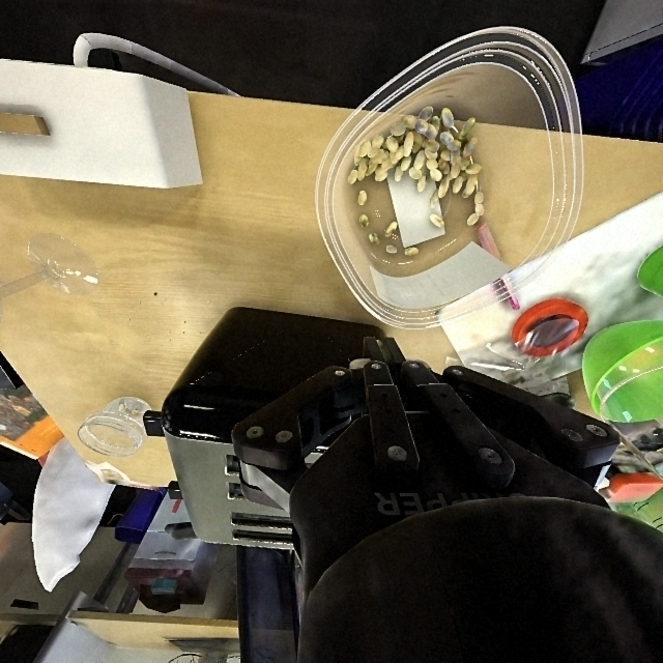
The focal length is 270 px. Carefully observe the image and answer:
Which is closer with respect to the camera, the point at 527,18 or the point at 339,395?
the point at 339,395

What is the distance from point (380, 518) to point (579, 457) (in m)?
0.07

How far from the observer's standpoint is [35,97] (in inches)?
7.97

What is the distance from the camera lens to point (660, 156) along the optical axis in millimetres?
266

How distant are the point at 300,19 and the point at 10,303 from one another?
3.129 feet

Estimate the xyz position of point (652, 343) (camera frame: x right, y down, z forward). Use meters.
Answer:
(0.353, 0.013, 0.291)

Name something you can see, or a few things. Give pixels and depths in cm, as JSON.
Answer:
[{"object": "green bowl", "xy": [639, 334], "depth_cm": 31.0}, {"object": "white sheet", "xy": [62, 482], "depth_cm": 68.0}, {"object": "clear wine glass", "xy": [79, 272], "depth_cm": 33.2}, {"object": "flat brown strip", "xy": [10, 121], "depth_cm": 20.2}]

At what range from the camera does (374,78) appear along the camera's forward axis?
78.3cm

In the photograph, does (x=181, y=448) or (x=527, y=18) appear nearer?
(x=181, y=448)

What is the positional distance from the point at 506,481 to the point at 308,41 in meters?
1.09

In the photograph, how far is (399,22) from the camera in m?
0.72

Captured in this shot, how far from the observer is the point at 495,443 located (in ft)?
0.25

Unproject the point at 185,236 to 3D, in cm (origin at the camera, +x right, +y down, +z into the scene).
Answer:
(-17.3, -11.2, 31.4)

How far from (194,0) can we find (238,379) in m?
1.07

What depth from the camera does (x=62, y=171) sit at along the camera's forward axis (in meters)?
0.23

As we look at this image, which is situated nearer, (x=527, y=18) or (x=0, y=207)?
(x=0, y=207)

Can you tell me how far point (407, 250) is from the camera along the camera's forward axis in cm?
31.3

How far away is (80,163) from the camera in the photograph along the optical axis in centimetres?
22.6
